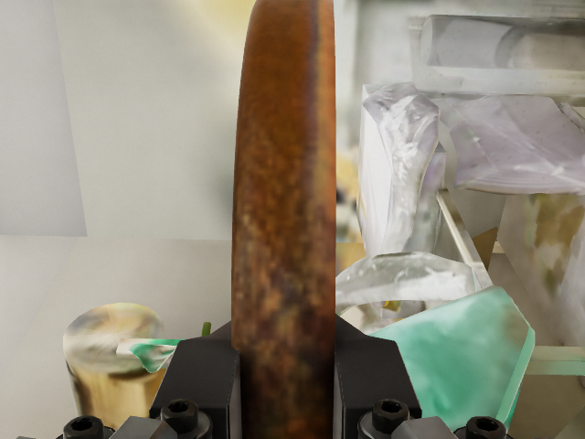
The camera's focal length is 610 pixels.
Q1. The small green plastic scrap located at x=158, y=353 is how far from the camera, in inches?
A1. about 23.5in

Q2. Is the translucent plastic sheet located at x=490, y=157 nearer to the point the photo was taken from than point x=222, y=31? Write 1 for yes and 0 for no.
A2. 1

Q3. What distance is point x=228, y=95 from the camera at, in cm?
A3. about 137.4cm

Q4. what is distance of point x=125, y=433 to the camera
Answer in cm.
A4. about 7.6cm

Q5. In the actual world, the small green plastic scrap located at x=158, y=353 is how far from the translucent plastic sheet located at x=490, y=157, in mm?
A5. about 692mm

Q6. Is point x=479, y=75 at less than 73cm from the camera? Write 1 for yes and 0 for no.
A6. 0

